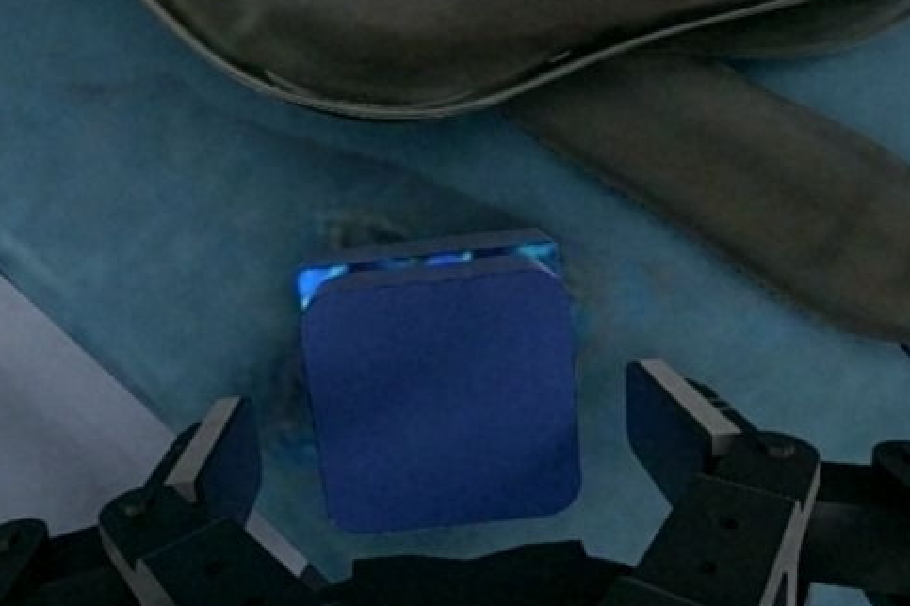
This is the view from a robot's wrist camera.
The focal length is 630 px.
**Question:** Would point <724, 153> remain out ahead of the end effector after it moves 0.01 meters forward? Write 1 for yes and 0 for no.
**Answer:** 1

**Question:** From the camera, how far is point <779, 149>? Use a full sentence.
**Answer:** From the viewpoint of this photo, point <779, 149> is 0.17 meters away.

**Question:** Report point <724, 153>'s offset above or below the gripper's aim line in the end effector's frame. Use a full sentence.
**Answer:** Viewed through the wrist-mounted camera, point <724, 153> is displaced vertically from the gripper's boresight by 0.06 meters up.

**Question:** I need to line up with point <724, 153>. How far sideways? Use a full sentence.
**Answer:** Taken left-right from the claw, point <724, 153> is located 0.08 meters right.

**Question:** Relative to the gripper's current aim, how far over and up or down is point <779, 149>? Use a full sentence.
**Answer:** Centering the claw on point <779, 149> means moving it 0.09 meters right and 0.06 meters up.

